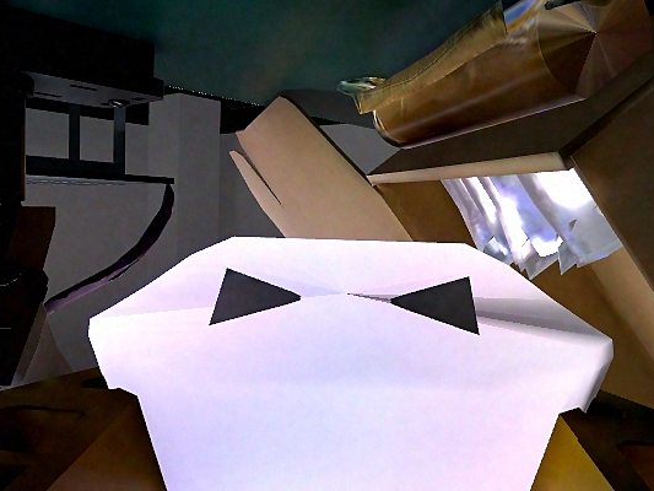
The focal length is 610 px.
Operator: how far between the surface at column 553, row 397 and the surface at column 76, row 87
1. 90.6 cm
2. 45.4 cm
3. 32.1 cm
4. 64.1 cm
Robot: 3. 32.1 cm
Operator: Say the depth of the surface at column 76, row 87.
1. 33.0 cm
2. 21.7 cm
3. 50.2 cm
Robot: 1. 33.0 cm
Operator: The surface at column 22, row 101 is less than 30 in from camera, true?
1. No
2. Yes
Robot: 2. Yes
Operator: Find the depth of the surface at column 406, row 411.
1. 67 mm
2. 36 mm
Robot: 1. 67 mm
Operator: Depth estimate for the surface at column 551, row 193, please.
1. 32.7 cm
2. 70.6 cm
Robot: 1. 32.7 cm
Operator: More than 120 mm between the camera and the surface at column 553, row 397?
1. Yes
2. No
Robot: 2. No
